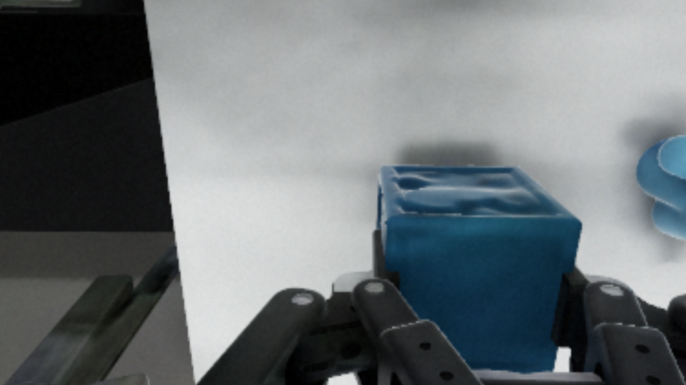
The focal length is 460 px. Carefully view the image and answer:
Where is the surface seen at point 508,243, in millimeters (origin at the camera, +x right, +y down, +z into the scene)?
(47, 15, 129)

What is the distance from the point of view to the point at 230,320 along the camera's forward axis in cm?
23.5

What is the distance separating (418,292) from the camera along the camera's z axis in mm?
135

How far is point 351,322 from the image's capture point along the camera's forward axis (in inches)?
4.47

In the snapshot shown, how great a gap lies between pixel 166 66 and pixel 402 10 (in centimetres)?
9.7

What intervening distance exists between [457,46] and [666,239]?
134 mm

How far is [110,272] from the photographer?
3.085ft

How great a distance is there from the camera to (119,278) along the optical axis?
0.298 meters

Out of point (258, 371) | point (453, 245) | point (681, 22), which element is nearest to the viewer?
point (258, 371)

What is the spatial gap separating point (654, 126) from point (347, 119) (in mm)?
129

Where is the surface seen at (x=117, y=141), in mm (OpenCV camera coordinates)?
(-301, -67, 627)

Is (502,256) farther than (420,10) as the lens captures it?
No

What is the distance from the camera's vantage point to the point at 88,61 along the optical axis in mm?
403

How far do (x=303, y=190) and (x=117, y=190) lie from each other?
1.753ft

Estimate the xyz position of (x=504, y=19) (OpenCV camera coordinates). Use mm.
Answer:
(63, -67, 181)

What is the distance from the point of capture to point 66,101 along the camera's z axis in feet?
1.221

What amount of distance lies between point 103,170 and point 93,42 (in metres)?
0.275

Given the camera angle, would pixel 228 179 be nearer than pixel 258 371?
No

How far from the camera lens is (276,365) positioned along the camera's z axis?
0.305 feet

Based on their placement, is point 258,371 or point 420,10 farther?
point 420,10

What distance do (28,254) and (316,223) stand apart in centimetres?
95.2

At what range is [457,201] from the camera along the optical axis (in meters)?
0.139

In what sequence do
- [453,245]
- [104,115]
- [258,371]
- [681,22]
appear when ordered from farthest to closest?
[104,115]
[681,22]
[453,245]
[258,371]
